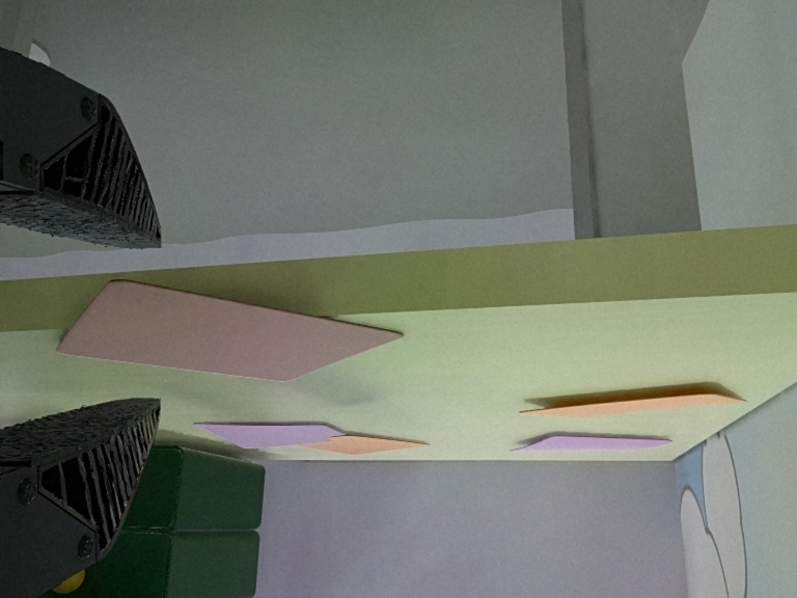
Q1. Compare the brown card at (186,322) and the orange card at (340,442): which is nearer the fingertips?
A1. the brown card

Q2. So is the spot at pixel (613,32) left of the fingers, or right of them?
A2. right

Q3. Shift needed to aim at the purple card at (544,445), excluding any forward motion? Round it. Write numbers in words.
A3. fifteen centimetres to the right; ten centimetres down

